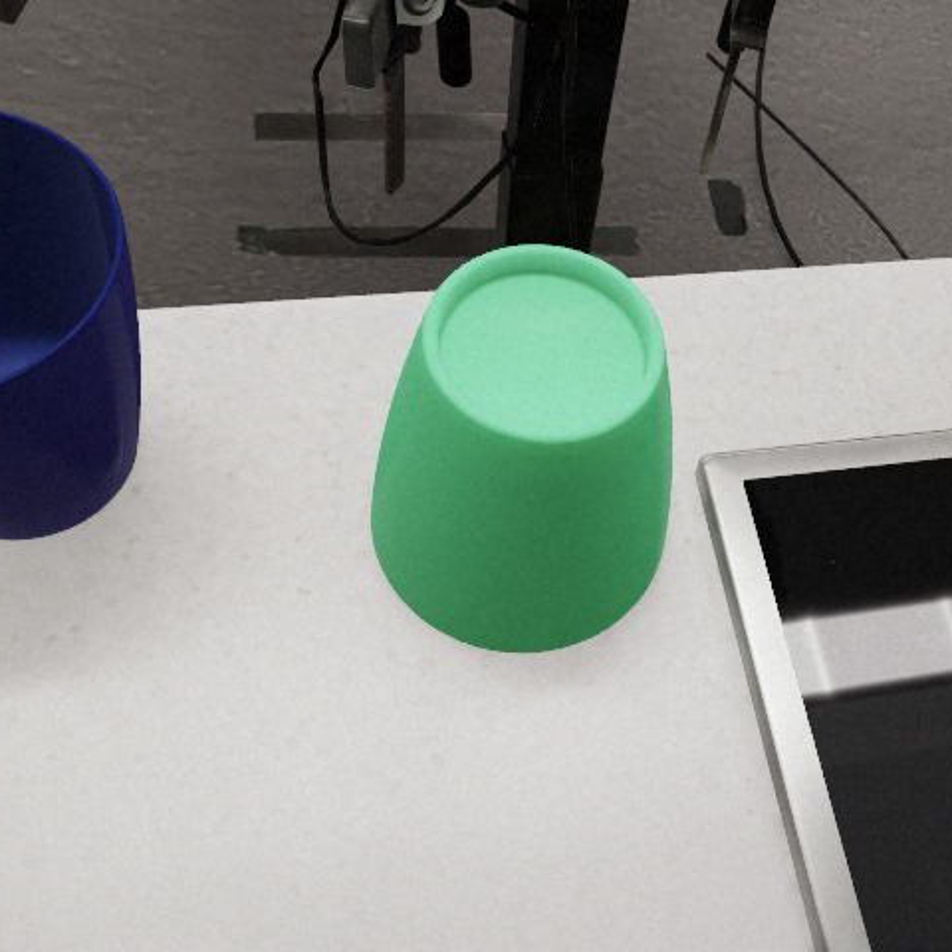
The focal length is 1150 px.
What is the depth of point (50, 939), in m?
0.240
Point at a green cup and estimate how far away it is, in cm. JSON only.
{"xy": [514, 407], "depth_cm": 23.5}
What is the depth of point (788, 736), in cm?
28.0
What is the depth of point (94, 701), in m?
0.265
